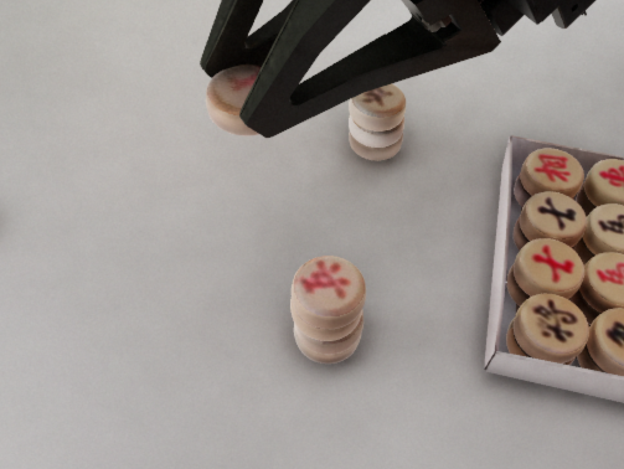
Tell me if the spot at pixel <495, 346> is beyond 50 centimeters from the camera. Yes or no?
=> no
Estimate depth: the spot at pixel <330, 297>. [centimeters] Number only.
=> 22.4
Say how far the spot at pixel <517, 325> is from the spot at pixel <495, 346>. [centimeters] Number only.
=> 1.5
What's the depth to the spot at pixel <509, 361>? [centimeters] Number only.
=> 23.5
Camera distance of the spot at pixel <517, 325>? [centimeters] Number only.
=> 24.1
